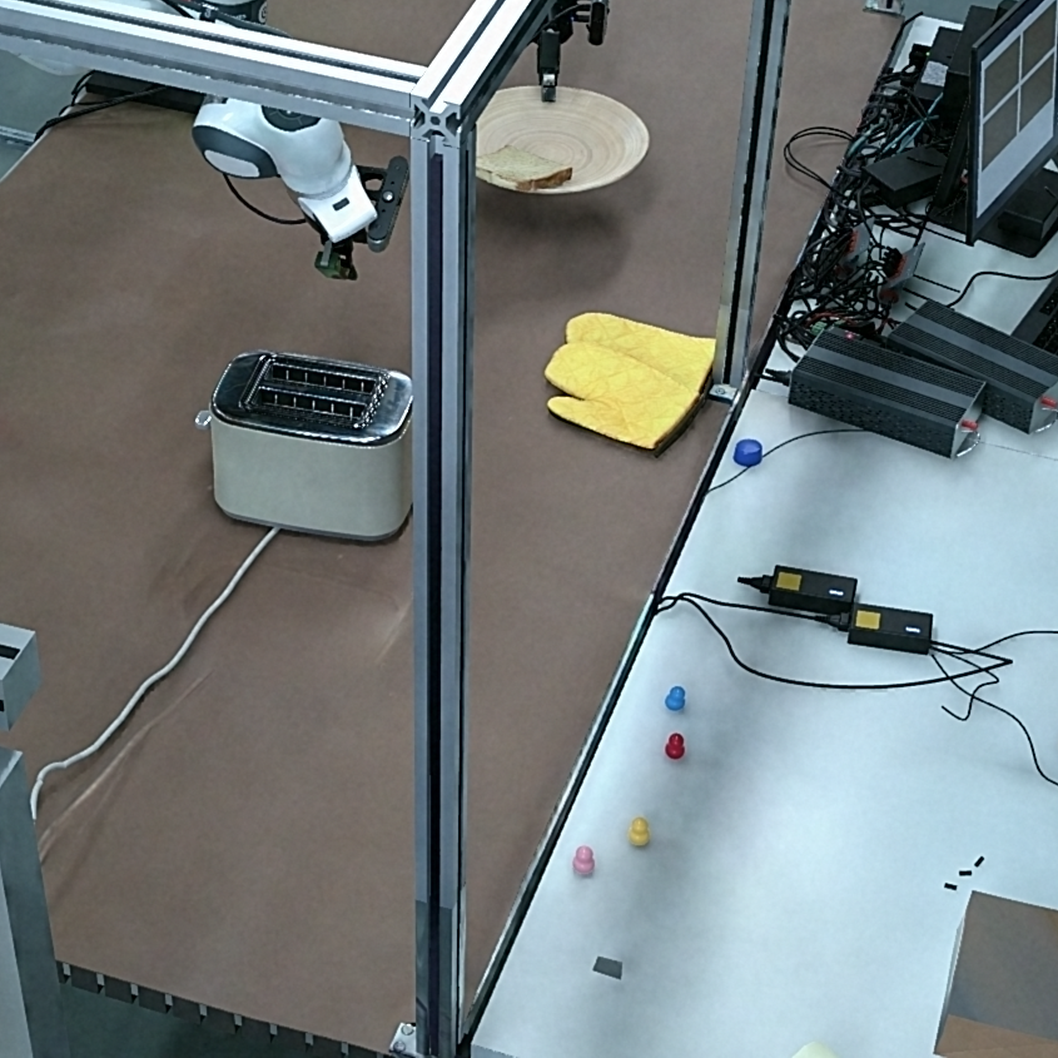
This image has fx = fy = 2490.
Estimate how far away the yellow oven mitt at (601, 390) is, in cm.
364.5
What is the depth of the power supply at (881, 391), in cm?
347.3
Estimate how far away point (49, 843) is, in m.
2.795
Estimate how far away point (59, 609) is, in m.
3.093
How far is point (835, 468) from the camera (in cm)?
340.3
